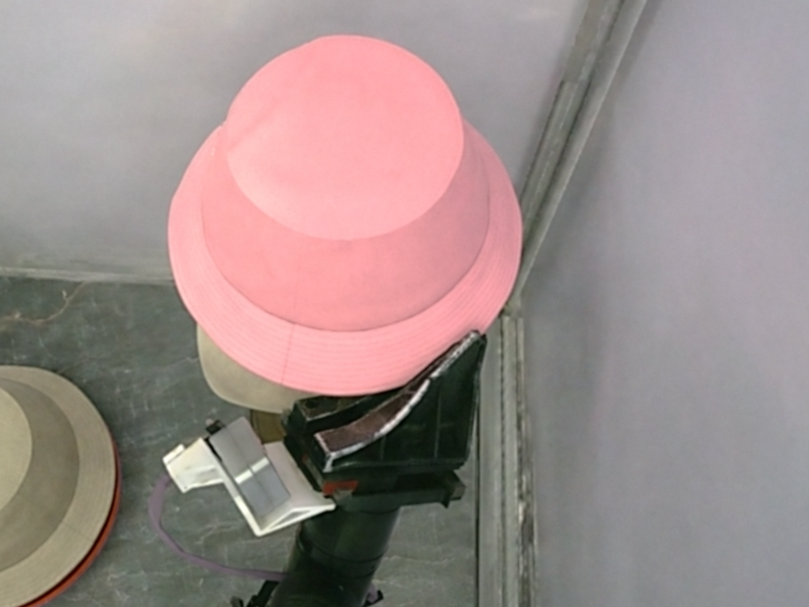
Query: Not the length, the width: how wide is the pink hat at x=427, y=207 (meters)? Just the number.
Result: 0.210
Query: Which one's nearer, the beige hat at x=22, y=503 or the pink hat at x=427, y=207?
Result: pink hat
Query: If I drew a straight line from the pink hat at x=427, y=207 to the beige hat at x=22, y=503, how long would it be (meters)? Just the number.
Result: 0.527
